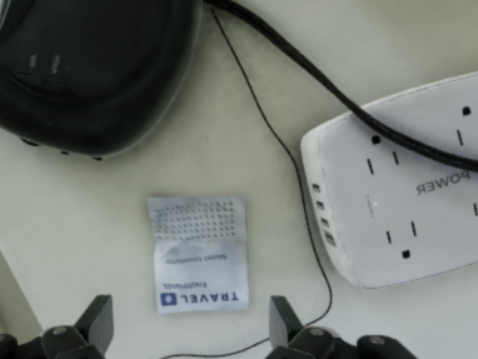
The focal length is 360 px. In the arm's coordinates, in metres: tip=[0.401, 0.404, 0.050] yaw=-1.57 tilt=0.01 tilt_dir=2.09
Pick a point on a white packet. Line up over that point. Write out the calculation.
White packet: at (187, 240)
Where the gripper would land: (193, 275)
Gap right in the picture ≈ -0.004 m
Gap up in the picture ≈ 0.023 m
Picture right, in the arm's axes = (cos(yaw), sin(yaw)) = (cos(-1.57), sin(-1.57)) = (0.001, -1.000)
Picture up, in the arm's axes = (-sin(yaw), cos(yaw)) = (1.000, 0.001)
Move = gap right × picture right + gap up × picture up = -0.004 × (0.001, -1.000) + 0.023 × (1.000, 0.001) = (0.023, 0.004) m
Goal = tip + move = (0.401, 0.404) + (0.023, 0.004) = (0.424, 0.408) m
Distance to move = √(0.023² + 0.004²) = 0.023 m
Lined up before moving (within 0.02 m)? 0.023 ≥ 0.02, so no
